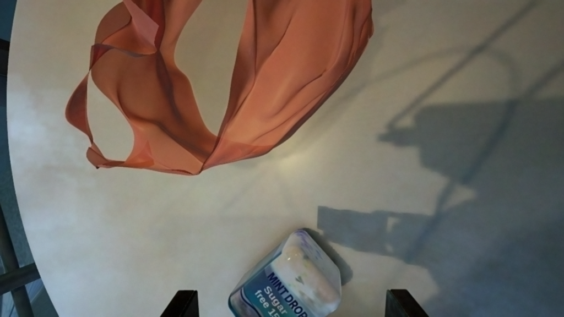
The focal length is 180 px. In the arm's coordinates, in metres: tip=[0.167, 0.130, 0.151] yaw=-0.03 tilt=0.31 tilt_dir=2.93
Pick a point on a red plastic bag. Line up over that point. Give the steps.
Red plastic bag: pixel (305, 41)
Spot straight below the gripper: (317, 210)
Error right in the image ~ -0.002 m
Error up in the image ~ 0.122 m
Image right, in the arm's axes = (cos(yaw), sin(yaw)) = (cos(-0.03), sin(-0.03)) = (1.000, -0.030)
Image up, in the arm's axes = (-sin(yaw), cos(yaw)) = (0.030, 1.000)
Move = error right * image right + error up * image up = -0.002 * (1.000, -0.030) + 0.122 * (0.030, 1.000) = (0.002, 0.122) m
Target = tip + move = (0.167, 0.130) + (0.002, 0.122) = (0.169, 0.252) m
Distance to move = sqrt(0.002**2 + 0.122**2) = 0.122 m
Lined up to begin with (within 0.02 m)? 0.122 >= 0.02, so no
